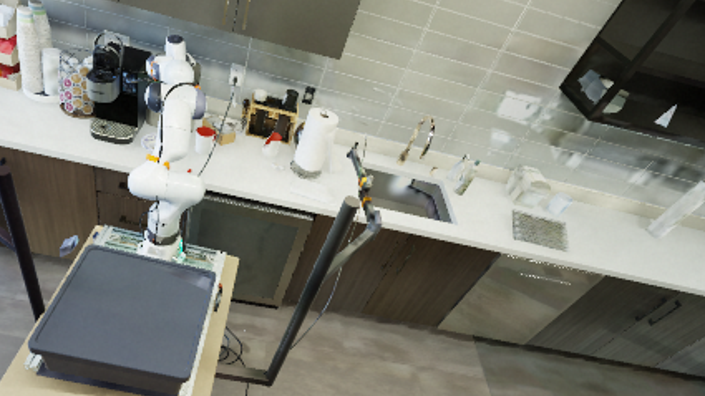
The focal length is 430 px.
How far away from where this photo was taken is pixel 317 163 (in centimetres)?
220.2

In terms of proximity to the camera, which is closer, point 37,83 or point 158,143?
point 158,143

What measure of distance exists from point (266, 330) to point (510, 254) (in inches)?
54.82

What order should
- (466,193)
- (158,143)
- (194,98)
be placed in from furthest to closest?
(466,193) > (194,98) > (158,143)

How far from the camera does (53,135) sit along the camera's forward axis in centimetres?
183.3

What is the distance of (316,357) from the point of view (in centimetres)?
244.4

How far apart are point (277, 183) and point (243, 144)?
1.083 feet

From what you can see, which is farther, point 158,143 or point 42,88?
point 42,88

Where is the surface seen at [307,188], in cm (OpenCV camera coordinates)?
(-22.7, -4.9, 215.3)

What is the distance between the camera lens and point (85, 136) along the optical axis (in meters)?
1.90

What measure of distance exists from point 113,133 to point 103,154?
130 millimetres

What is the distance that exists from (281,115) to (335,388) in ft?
4.99

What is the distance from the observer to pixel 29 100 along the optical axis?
195.2 centimetres

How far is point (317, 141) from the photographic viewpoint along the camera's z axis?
2.11 meters

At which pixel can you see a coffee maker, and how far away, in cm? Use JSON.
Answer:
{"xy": [126, 106], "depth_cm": 194.3}

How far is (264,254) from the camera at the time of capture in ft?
7.27

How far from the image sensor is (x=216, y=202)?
6.462 feet

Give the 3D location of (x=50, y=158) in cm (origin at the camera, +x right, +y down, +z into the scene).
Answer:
(-136.4, -18.7, 179.7)
